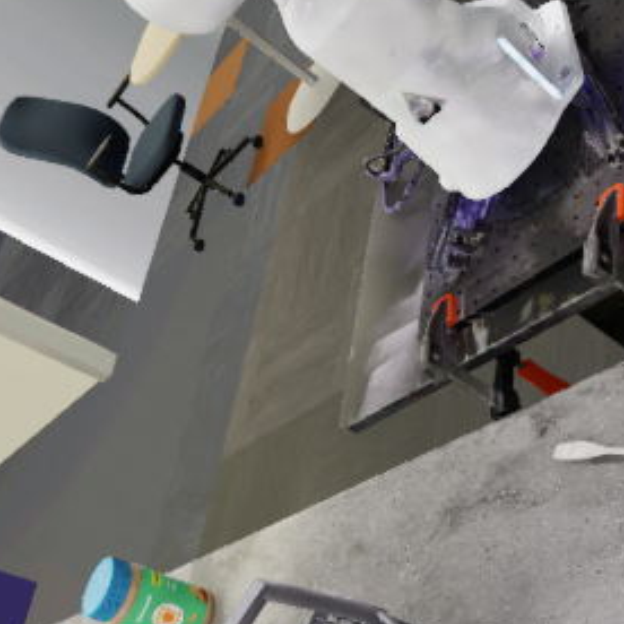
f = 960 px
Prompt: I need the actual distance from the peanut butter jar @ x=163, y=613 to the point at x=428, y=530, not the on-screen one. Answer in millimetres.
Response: 385

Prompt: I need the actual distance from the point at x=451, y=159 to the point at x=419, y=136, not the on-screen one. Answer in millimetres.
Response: 35

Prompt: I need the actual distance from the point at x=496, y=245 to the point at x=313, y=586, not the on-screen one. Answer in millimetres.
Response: 390

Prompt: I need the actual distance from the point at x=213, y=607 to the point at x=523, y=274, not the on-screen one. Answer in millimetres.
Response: 538

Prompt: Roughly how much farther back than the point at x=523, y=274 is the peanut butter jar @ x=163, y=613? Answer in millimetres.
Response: 188

